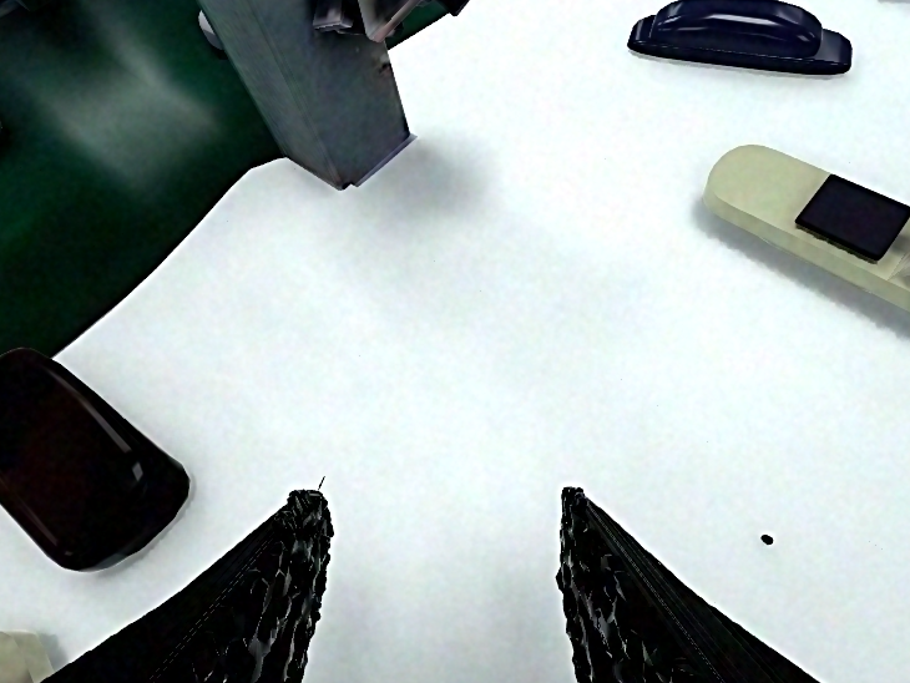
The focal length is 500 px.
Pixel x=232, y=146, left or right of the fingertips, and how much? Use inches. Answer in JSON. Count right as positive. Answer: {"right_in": -4.4}
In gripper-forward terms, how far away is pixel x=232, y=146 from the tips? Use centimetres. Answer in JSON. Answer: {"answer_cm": 20.3}
